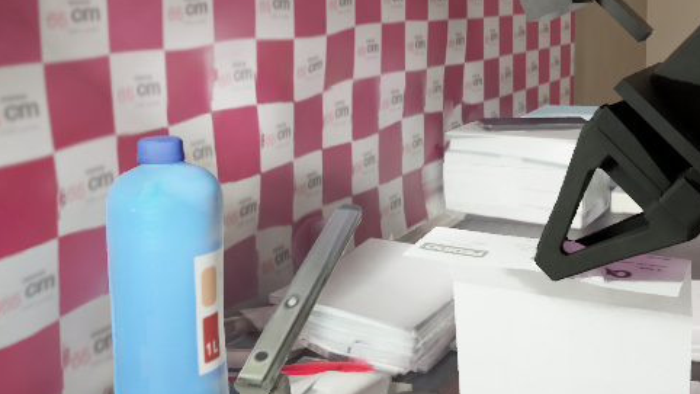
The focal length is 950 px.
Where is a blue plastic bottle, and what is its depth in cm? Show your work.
Pixel: (166, 375)
Edge pixels: (110, 310), (223, 307)
Size in pixels = √((223 − 110)² + (310 − 307)²) = 113 px
Real size ≈ 7.6 cm
Depth = focal length × real size ÷ size in pixels = 950 × 7.6 ÷ 113 = 63.9 cm
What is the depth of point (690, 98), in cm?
39.8
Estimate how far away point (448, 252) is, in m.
0.49
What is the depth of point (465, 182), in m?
1.33
